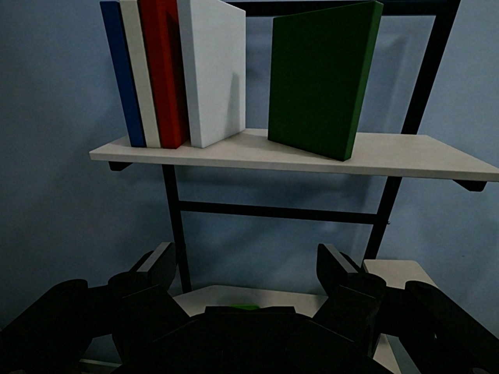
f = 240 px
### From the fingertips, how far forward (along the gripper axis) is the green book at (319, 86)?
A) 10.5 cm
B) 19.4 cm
B) 19.4 cm

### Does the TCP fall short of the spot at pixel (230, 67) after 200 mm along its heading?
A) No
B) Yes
B) Yes

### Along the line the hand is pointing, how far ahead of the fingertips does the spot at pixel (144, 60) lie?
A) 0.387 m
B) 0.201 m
B) 0.201 m

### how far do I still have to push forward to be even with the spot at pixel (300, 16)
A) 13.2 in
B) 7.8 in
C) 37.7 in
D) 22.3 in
B) 7.8 in

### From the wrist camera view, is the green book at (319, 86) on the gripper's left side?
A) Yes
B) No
B) No

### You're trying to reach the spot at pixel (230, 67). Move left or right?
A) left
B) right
A) left

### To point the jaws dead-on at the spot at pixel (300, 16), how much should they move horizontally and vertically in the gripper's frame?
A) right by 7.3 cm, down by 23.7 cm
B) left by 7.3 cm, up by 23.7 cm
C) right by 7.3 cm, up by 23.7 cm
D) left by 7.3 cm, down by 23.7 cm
C) right by 7.3 cm, up by 23.7 cm

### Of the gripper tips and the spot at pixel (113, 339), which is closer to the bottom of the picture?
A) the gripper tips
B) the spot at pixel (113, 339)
B) the spot at pixel (113, 339)

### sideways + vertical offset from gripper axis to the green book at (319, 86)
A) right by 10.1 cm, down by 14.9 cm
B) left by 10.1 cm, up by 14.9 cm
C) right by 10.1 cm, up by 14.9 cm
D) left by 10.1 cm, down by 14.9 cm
C) right by 10.1 cm, up by 14.9 cm

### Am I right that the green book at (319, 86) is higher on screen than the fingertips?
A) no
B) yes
B) yes

